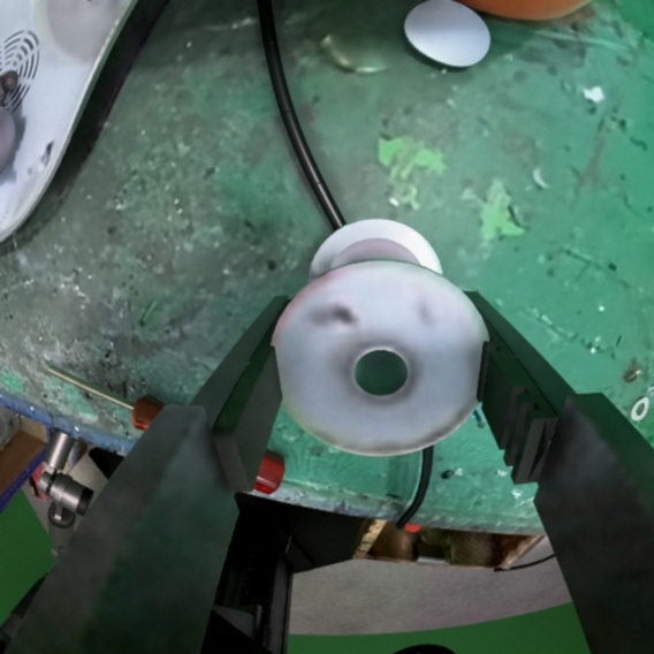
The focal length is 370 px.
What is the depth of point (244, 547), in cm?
74.5
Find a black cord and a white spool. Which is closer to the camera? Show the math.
Black cord: pixel (293, 121), depth ≈ 13.8 cm
White spool: pixel (409, 351), depth ≈ 6.7 cm
Compare the depths: 6.7 < 13.8
Closer: white spool
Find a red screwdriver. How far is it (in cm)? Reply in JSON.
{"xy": [143, 405], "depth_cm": 17.8}
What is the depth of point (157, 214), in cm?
15.3
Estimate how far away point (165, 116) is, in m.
0.133
